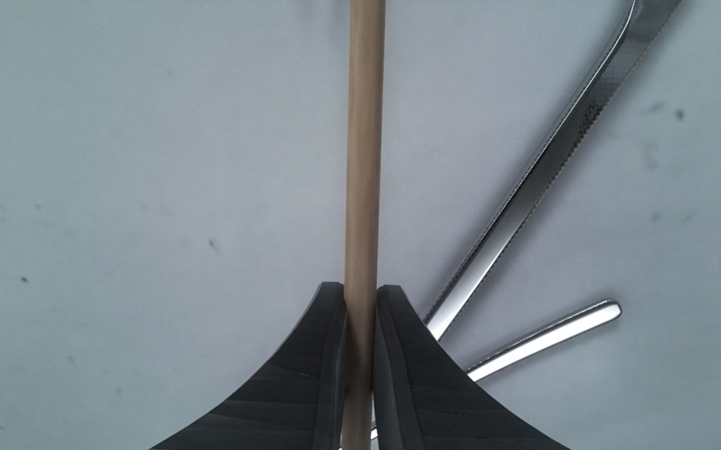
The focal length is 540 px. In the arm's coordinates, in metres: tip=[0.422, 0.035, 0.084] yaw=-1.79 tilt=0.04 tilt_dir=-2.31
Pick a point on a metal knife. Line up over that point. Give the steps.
Metal knife: at (508, 214)
Spot straight below the gripper: (352, 230)
Gap right in the picture ≈ 0.047 m
Gap up in the picture ≈ 0.008 m
Picture right, in the arm's axes = (cos(yaw), sin(yaw)) = (cos(-1.79), sin(-1.79)) = (-0.217, -0.976)
Picture up, in the arm's axes = (-sin(yaw), cos(yaw)) = (0.976, -0.217)
Move = gap right · picture right + gap up · picture up = 0.047 · (-0.217, -0.976) + 0.008 · (0.976, -0.217) = (-0.002, -0.048) m
New position = tip + move = (0.422, 0.035) + (-0.002, -0.048) = (0.420, -0.013) m
Distance to move = √((-0.002)² + (-0.048)²) = 0.048 m
Lined up before moving (within 0.02 m)? 0.048 ≥ 0.02, so no
